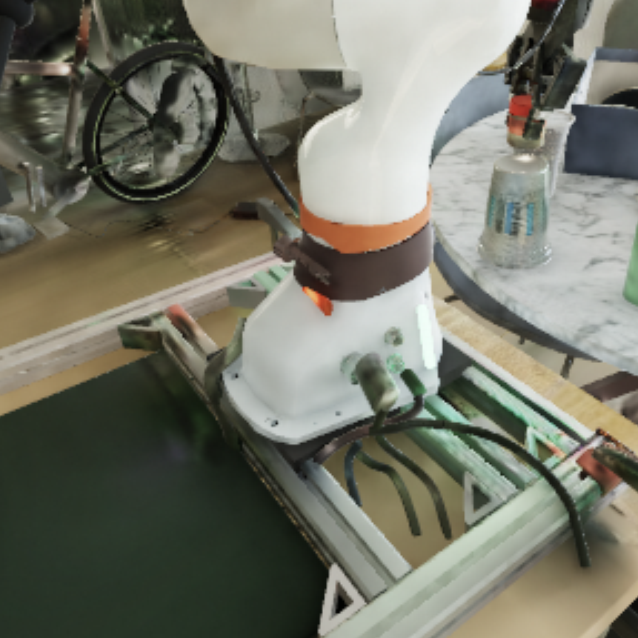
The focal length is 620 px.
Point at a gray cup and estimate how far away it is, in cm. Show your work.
Pixel: (503, 238)
Endpoints: (514, 153), (514, 271)
Apparent size = 271 − 153 = 118 px
Real size ≈ 14.5 cm
Depth = focal length × real size / apparent size = 620 × 14.5 / 118 = 76.2 cm
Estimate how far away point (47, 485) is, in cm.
53.1
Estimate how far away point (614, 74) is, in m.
1.137
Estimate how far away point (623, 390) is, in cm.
119.8
